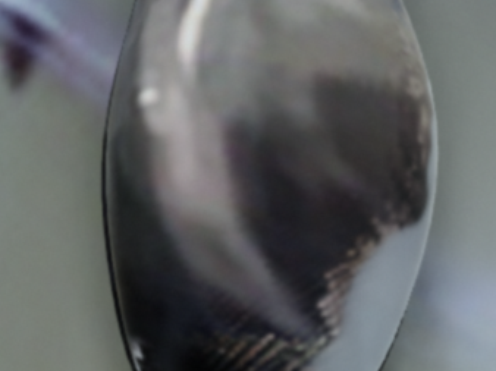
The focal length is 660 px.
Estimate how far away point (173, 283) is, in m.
0.103
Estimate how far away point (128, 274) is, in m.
0.108
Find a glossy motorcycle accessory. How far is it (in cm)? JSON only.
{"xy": [294, 203], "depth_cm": 9.7}
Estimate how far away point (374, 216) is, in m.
0.099
